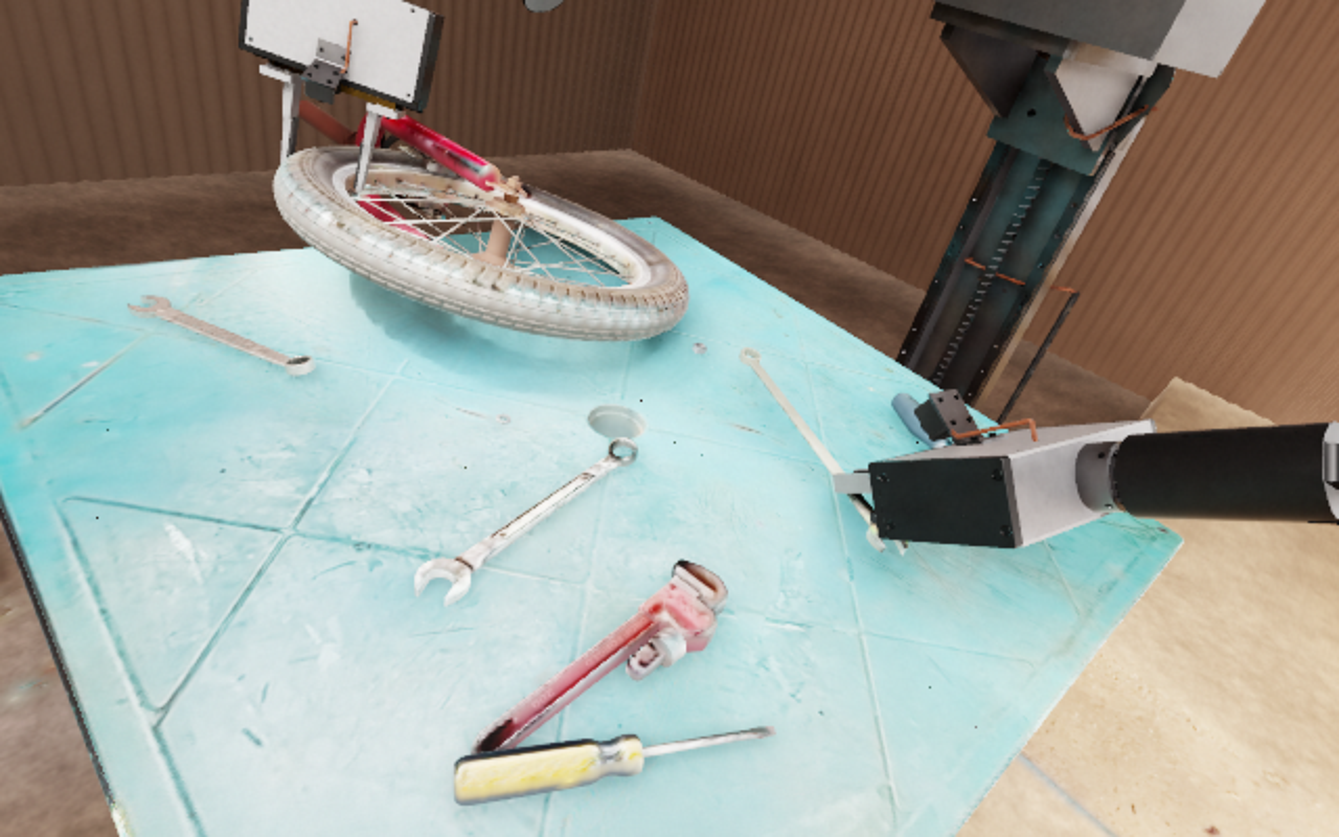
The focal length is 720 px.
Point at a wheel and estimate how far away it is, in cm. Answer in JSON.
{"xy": [609, 317], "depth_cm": 60.6}
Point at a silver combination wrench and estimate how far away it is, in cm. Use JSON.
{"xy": [540, 511], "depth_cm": 49.7}
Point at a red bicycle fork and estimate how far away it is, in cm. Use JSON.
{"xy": [415, 132], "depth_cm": 75.1}
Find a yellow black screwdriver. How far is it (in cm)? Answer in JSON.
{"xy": [534, 760], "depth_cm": 33.8}
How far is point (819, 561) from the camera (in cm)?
52.8
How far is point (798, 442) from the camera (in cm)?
65.2
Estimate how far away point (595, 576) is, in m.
0.469
